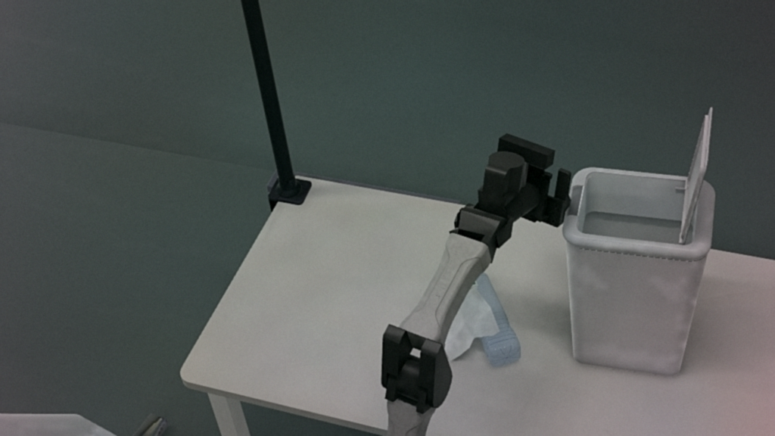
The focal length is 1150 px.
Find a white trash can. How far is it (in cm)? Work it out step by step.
Location: (648, 313)
Edges: (562, 231), (711, 243)
Apparent span = sqrt((711 - 562)**2 + (243 - 231)**2) = 149 px
Real span ~ 24.3 cm
Distance = focal length * real span / apparent span = 1150 * 24.3 / 149 = 187.6 cm
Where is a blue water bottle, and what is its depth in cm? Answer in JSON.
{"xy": [502, 345], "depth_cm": 214.6}
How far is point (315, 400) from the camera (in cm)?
216.3
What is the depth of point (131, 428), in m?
3.087
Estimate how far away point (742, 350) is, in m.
2.155
